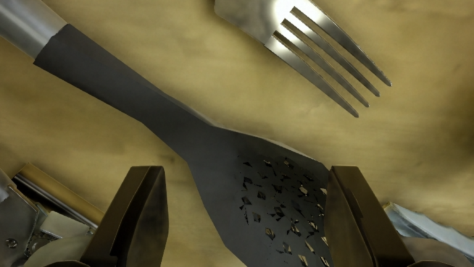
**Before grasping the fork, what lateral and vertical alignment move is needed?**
0.9 centimetres right; 4.0 centimetres up.

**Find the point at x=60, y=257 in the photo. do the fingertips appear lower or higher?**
Higher.

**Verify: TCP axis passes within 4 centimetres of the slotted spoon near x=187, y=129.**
Yes.

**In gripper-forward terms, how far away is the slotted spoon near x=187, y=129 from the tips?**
About 6.5 centimetres.

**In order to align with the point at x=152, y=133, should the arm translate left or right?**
Left.

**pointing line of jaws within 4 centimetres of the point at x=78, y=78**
No.

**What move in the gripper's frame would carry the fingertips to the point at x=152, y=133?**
4.5 centimetres left; 1.9 centimetres down; 8.6 centimetres forward.

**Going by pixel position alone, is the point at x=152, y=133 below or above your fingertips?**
Above.

